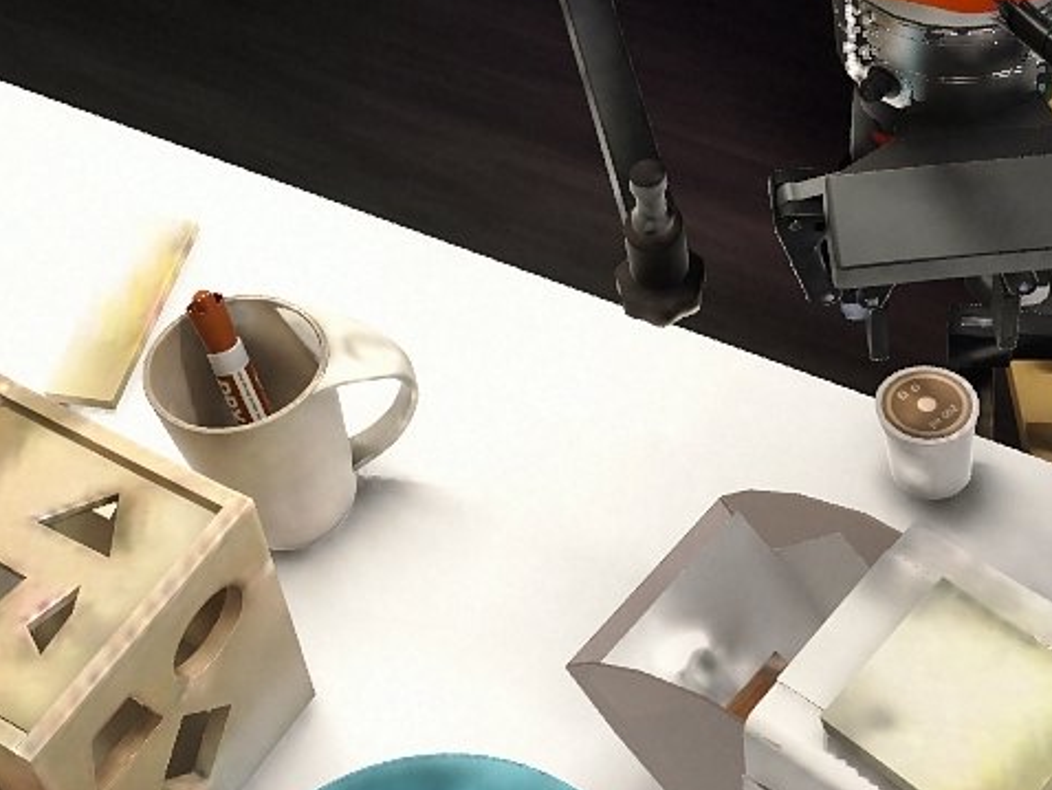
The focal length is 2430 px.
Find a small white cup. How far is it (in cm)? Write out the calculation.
Location: (916, 450)
Edges: (927, 368), (927, 499)
Size in pixels = 499 - 368 = 131 px
Real size ~ 6.0 cm
Depth = focal length * real size / size in pixels = 2430 * 6.0 / 131 = 111.3 cm
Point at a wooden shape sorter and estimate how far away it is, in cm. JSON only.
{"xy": [49, 485], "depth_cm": 101.6}
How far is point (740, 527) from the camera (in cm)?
102.3
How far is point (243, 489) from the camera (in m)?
1.102
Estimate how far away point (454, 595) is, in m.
1.117
